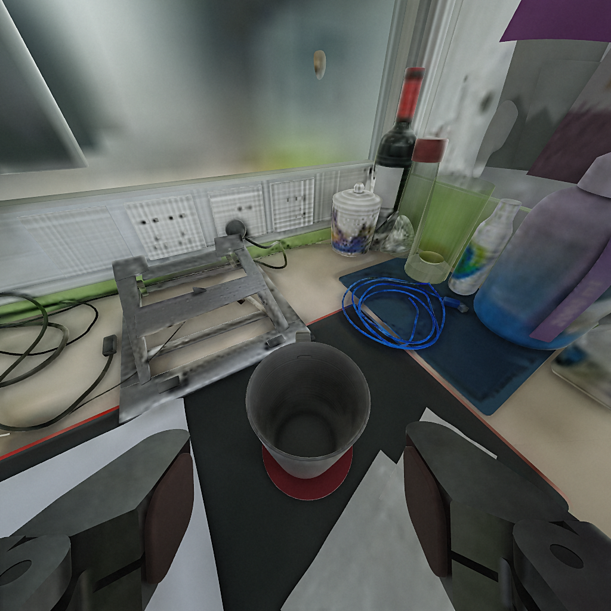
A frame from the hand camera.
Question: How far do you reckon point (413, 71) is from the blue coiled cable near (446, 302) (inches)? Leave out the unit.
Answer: 15

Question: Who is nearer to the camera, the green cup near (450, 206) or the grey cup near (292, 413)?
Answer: grey cup

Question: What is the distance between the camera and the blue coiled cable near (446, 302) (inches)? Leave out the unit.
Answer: 15

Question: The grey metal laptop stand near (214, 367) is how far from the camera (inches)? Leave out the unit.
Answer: 11

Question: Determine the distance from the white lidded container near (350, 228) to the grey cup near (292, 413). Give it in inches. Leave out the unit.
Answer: 14

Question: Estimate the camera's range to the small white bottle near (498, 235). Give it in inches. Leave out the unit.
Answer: 13

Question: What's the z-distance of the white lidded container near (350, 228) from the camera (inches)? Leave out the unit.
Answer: 18

